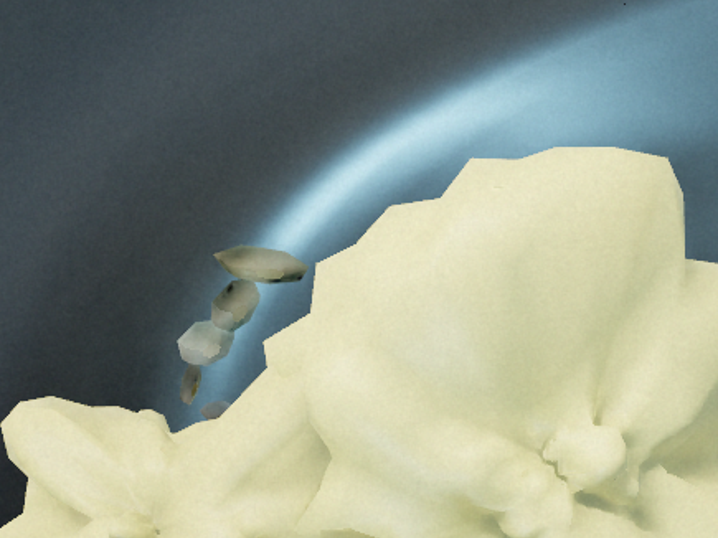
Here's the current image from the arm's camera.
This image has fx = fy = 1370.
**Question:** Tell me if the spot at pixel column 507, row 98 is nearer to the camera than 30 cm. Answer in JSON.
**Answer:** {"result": true}

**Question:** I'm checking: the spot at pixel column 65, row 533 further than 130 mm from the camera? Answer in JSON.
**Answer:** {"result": false}

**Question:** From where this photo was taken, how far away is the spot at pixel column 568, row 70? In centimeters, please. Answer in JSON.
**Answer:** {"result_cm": 19.0}

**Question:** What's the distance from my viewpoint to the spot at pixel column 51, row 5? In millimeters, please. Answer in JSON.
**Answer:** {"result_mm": 150}

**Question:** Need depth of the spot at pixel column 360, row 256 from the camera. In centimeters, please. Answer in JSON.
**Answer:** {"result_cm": 8.8}

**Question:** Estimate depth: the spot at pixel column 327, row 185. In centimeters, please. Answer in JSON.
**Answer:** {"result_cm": 20.1}

